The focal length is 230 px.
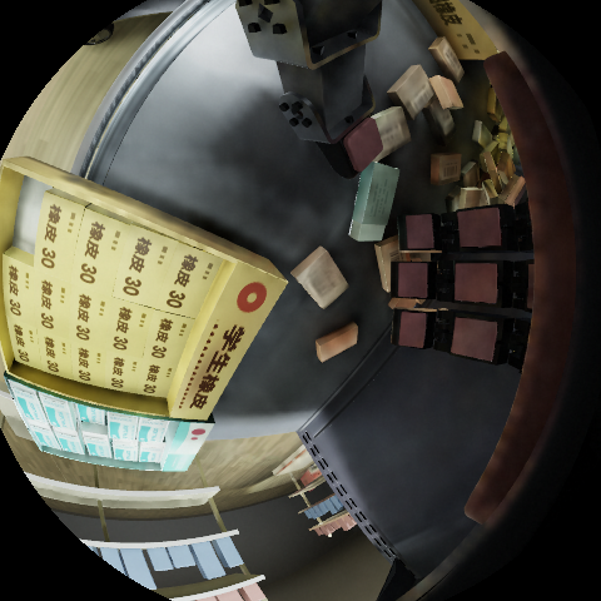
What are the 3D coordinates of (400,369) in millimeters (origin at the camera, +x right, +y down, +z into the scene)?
(113, 80, 240)

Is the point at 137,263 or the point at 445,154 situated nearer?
the point at 137,263

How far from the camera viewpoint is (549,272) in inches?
0.34

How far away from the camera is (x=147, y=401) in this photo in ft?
0.411

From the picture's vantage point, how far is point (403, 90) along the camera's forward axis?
9.1cm

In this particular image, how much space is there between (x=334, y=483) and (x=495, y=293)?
310 mm

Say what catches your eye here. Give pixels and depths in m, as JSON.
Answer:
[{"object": "yellow tray", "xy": [231, 293], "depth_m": 0.103}]

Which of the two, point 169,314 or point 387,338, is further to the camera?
point 387,338

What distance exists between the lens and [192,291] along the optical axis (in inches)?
4.27

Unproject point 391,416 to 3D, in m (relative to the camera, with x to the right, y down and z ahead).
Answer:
(0.104, 0.135, 0.231)

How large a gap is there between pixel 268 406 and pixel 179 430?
0.110 meters

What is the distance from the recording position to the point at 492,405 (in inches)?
5.98

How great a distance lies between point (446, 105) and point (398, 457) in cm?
33.6

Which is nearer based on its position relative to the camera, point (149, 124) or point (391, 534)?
point (149, 124)

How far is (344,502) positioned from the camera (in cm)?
23.0

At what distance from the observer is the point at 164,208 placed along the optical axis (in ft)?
0.296

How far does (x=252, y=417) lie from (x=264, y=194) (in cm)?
22.2

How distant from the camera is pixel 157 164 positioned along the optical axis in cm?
7.7
